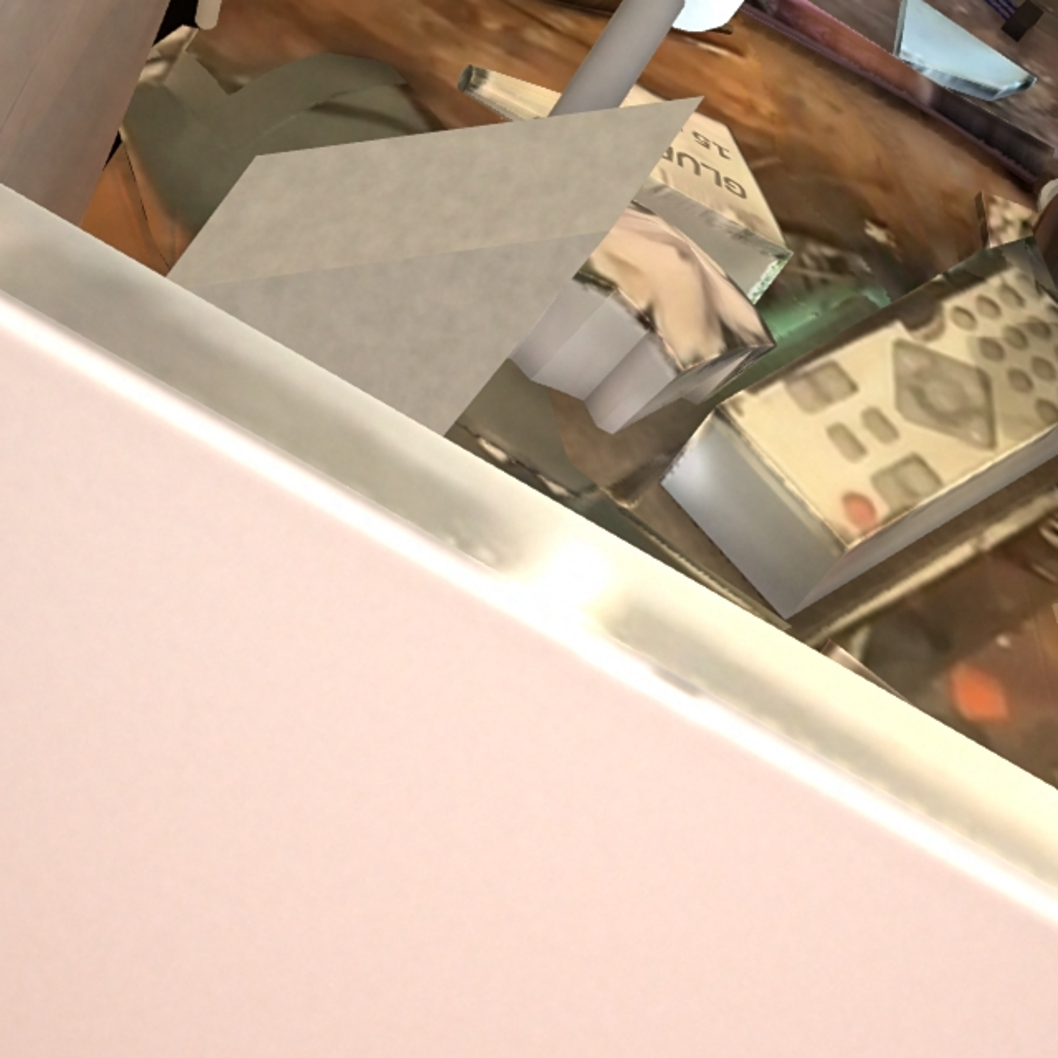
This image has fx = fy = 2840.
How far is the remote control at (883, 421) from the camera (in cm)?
61.8
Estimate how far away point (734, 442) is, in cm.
56.3
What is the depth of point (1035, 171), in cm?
71.6
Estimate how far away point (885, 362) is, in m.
0.600
